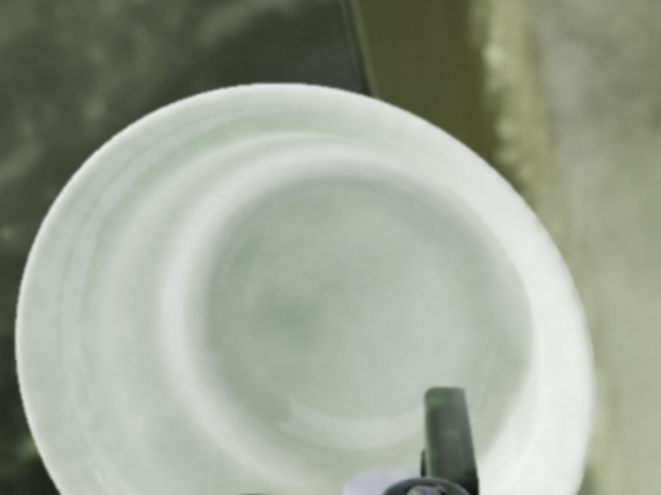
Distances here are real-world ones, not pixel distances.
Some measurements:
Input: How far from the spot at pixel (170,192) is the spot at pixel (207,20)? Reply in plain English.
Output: roughly 1.8 inches
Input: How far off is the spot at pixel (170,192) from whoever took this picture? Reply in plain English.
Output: Around 8.5 inches.
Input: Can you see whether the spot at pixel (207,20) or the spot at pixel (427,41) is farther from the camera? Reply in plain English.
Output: That would be the spot at pixel (427,41).
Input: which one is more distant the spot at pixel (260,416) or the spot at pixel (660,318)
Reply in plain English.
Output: the spot at pixel (660,318)
